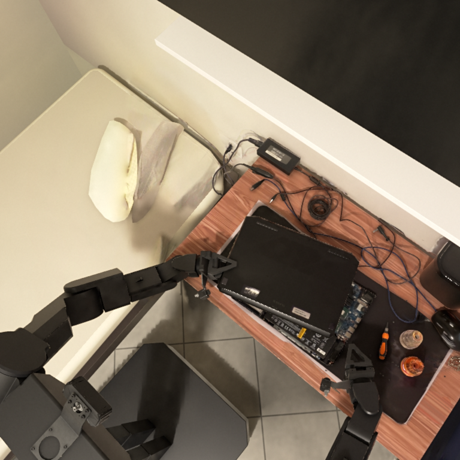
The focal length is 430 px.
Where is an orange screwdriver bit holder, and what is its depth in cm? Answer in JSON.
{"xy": [414, 368], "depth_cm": 119.0}
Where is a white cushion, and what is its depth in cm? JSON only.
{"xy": [112, 204], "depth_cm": 178.1}
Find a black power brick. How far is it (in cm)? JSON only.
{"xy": [274, 157], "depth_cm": 150.3}
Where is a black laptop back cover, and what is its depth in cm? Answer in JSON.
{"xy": [302, 297], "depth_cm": 126.7}
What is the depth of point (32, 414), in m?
0.812
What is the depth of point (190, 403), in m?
1.805
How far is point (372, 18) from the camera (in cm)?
51.0
